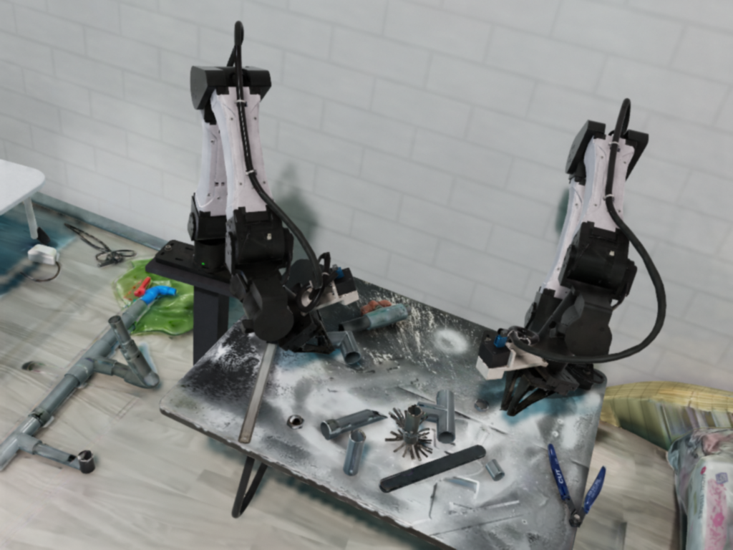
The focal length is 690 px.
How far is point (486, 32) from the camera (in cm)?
125.0
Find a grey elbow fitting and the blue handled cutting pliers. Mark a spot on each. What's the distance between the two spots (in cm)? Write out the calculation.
Grey elbow fitting: pixel (346, 349), depth ≈ 108.5 cm
Blue handled cutting pliers: pixel (561, 483), depth ≈ 97.8 cm
Offset in the image plane ≈ 35.8 cm
Depth offset = 108.5 − 97.8 = 10.7 cm
Straight-line distance = √(offset in the image plane² + depth offset²) = √(35.8² + 10.7²) = 37.4 cm
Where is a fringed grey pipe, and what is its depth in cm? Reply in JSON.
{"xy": [412, 423], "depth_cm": 96.5}
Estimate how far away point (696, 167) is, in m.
1.227
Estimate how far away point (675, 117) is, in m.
1.199
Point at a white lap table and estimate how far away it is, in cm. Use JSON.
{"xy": [17, 178], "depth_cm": 147.9}
